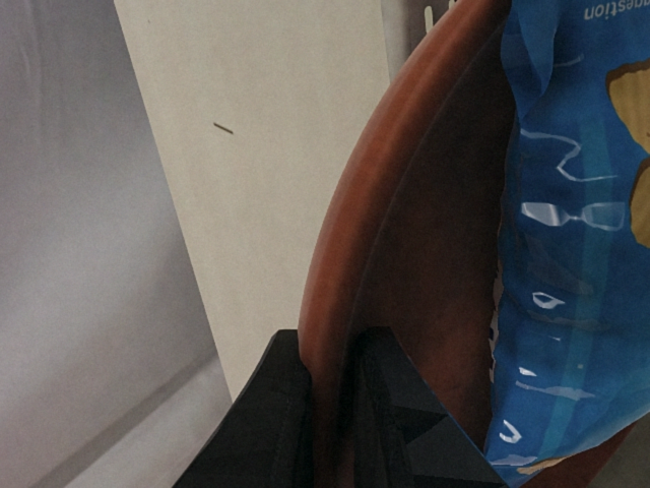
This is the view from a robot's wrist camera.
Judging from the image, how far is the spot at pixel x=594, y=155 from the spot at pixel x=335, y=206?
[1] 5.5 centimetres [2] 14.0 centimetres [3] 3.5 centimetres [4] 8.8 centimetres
[3] 3.5 centimetres
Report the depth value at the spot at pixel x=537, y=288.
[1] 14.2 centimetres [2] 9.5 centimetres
[2] 9.5 centimetres
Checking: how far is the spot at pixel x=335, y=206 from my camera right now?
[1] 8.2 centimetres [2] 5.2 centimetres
[1] 8.2 centimetres
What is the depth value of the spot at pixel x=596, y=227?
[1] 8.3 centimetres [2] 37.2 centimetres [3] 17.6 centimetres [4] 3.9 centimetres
[1] 8.3 centimetres
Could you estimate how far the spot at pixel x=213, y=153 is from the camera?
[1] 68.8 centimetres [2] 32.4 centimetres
[2] 32.4 centimetres
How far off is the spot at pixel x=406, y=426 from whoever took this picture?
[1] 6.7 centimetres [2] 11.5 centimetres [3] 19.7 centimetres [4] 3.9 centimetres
[1] 6.7 centimetres
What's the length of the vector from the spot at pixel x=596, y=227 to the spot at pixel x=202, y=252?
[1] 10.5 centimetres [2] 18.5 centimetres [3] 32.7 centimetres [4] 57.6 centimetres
[3] 32.7 centimetres
